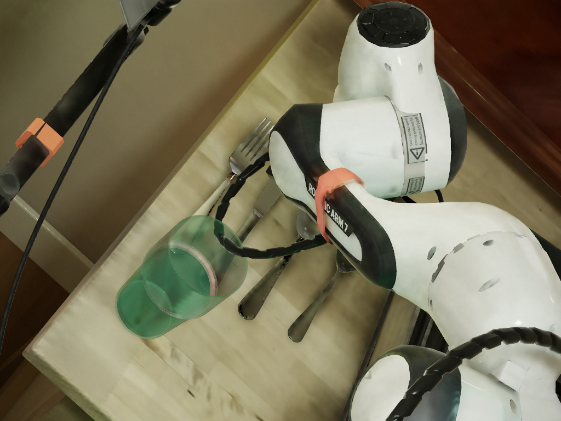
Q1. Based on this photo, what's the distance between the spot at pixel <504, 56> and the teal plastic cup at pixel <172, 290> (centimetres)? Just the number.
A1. 52

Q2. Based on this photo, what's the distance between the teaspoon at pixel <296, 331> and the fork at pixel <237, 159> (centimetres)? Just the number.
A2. 20

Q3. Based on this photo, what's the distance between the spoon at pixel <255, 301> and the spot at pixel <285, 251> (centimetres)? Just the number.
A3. 24

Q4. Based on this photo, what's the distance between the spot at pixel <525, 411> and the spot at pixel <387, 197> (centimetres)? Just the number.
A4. 37

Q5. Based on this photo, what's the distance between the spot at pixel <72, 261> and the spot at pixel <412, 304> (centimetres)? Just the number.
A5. 108

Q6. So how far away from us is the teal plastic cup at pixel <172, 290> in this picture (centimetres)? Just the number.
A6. 200

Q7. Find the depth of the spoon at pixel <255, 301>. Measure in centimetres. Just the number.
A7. 218

